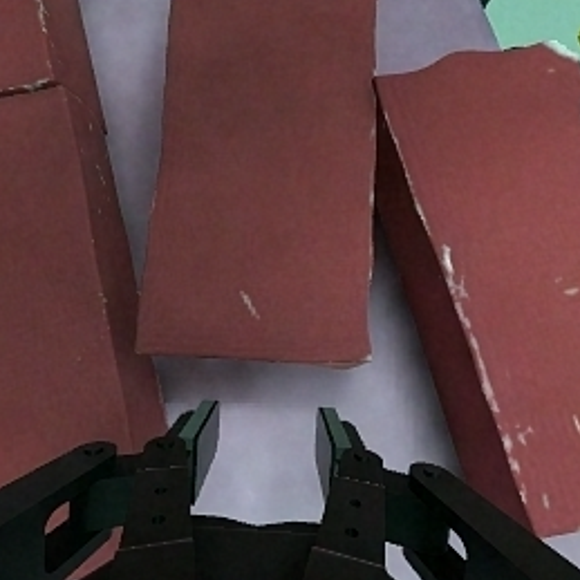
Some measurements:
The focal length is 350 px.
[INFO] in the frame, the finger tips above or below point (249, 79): below
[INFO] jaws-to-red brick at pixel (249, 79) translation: left: 1.2 cm, up: 17.1 cm, forward: 5.7 cm
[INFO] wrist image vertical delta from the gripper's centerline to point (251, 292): up: 5.5 cm
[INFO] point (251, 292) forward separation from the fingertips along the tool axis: 3.3 cm
